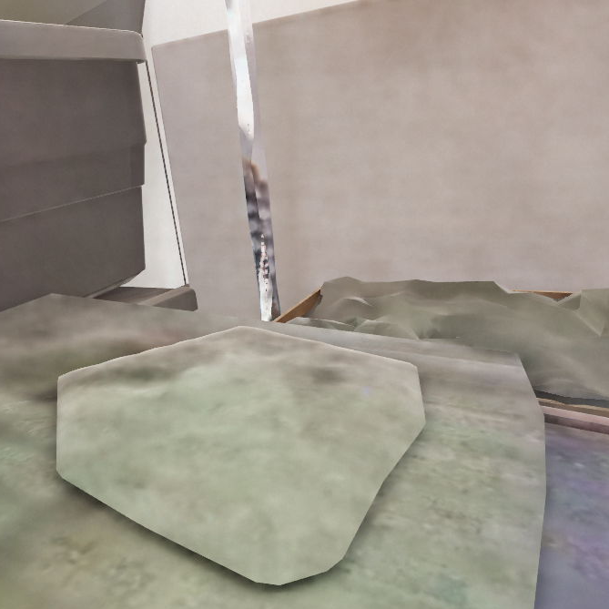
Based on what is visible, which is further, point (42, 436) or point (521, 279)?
point (521, 279)

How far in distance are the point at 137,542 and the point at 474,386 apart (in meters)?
0.20

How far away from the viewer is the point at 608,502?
0.664ft

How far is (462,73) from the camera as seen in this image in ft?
1.59

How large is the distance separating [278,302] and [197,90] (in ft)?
0.84

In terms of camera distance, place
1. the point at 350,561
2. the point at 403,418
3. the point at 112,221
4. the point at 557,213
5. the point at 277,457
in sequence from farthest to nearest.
the point at 112,221
the point at 557,213
the point at 403,418
the point at 277,457
the point at 350,561

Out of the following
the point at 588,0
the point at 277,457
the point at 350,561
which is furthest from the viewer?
the point at 588,0

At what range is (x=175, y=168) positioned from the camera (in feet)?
2.18

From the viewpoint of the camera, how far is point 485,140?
492 mm

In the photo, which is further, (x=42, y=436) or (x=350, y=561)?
(x=42, y=436)

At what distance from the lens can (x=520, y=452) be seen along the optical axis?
0.23m

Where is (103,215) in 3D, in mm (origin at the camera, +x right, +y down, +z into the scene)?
(-233, -102, 626)

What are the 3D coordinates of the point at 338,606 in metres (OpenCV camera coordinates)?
(0.010, 0.088, 0.151)

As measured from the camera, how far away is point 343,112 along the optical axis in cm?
54.6

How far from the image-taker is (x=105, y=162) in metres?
0.61

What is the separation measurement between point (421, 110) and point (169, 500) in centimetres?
43.8

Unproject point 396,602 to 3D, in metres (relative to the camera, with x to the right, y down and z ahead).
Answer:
(0.027, 0.087, 0.152)

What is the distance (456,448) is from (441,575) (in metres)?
0.08

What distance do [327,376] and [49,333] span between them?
240 mm

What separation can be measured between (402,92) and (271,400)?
14.76 inches

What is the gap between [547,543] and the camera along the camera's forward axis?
181 millimetres

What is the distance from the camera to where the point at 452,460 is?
225 millimetres

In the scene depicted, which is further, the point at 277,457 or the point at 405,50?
the point at 405,50
